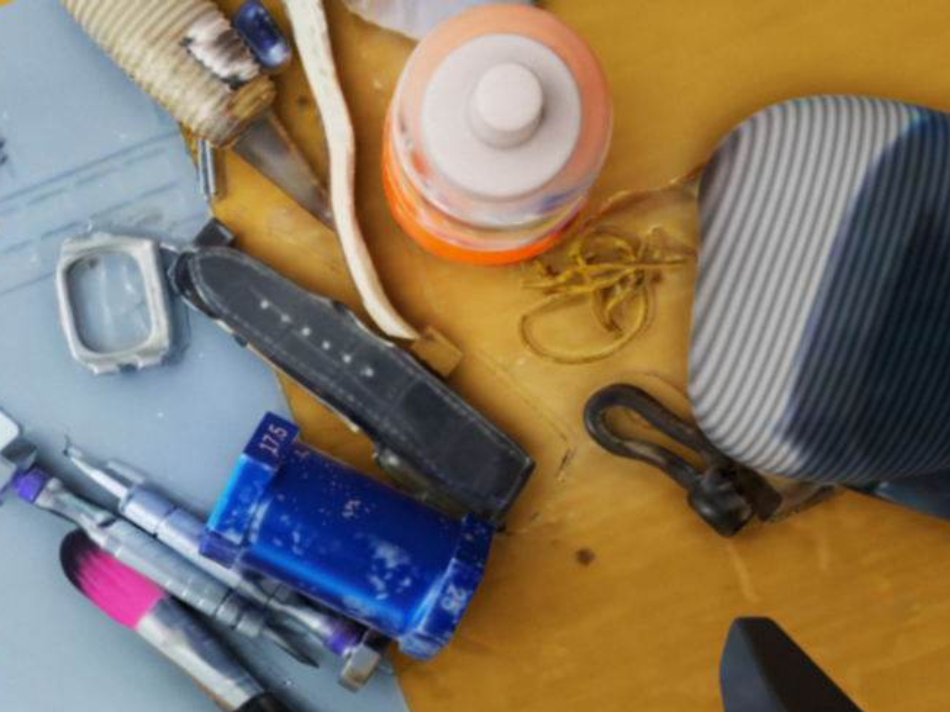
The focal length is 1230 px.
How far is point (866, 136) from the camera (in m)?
0.311
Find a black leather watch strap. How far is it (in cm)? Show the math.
Location: (488, 483)
Edges: (189, 243), (510, 508)
Span in the image = √((510 - 189)² + (508 - 243)²) = 416 px
Real span ≈ 11.7 cm
Depth = focal length · real span / span in the image = 1230 · 11.7 / 416 = 34.6 cm
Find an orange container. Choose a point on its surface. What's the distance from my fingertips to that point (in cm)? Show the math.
Where the fingertips would meet: at (353, 646), depth ≈ 14.5 cm
Orange container: at (504, 95), depth ≈ 24.8 cm
Forward = object depth - fingertip depth = 24.8 - 14.5 = 10.3 cm
Right of the fingertips ≈ 3.0 cm
Down from the fingertips ≈ -9.6 cm
Total distance = √(forward² + right² + down²) = √(10.3² + 3.0² + (-9.6)²) = 14.4 cm
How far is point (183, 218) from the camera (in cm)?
35.4
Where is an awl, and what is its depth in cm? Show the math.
Location: (205, 50)
Edges: (185, 128), (253, 54)
Span in the image = √((253 - 185)² + (128 - 54)²) = 100 px
Real span ≈ 2.7 cm
Depth = focal length · real span / span in the image = 1230 · 2.7 / 100 = 33.2 cm
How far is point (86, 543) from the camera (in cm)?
35.5
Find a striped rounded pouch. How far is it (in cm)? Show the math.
Location: (889, 365)
Edges: (873, 498), (897, 100)
Span in the image = √((897 - 873)² + (498 - 100)²) = 399 px
Real span ≈ 10.5 cm
Depth = focal length · real span / span in the image = 1230 · 10.5 / 399 = 32.4 cm
